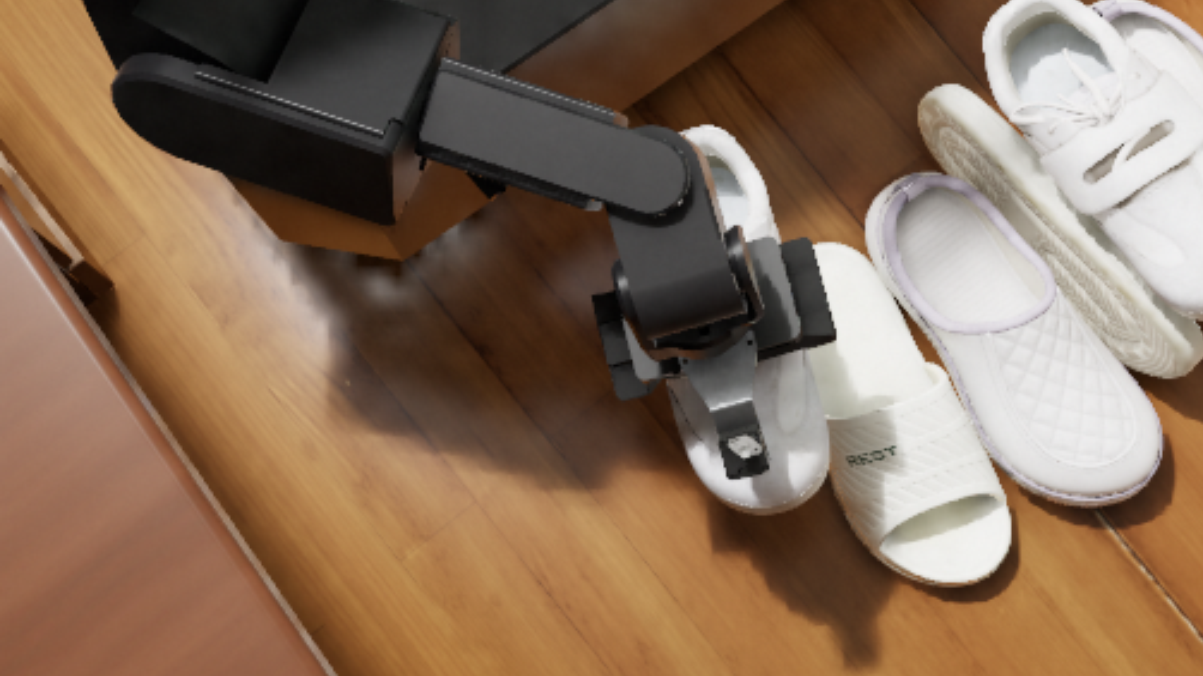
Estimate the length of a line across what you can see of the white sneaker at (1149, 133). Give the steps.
True size ≈ 10.3 cm
Edges: (1073, 203), (1191, 96)
Size in the image = √((1191 - 1073)² + (203 - 96)²) = 159 px
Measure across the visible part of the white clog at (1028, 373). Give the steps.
True size ≈ 26.6 cm
Edges: (886, 188), (1124, 498)
Size in the image = √((1124 - 886)² + (498 - 188)²) = 391 px
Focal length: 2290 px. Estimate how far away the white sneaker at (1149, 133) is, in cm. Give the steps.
Depth = focal length · true size / size in the image = 2290 · 10.3 / 159 = 148.3 cm
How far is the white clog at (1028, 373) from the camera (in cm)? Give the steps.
Depth = focal length · true size / size in the image = 2290 · 26.6 / 391 = 155.8 cm
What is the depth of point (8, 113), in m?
1.64
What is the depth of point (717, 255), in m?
1.26
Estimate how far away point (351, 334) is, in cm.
161.4
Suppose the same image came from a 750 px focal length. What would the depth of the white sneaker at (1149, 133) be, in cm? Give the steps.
Depth = focal length · true size / size in the image = 750 · 10.3 / 159 = 48.6 cm
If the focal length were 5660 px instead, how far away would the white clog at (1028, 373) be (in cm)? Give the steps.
Depth = focal length · true size / size in the image = 5660 · 26.6 / 391 = 385.1 cm
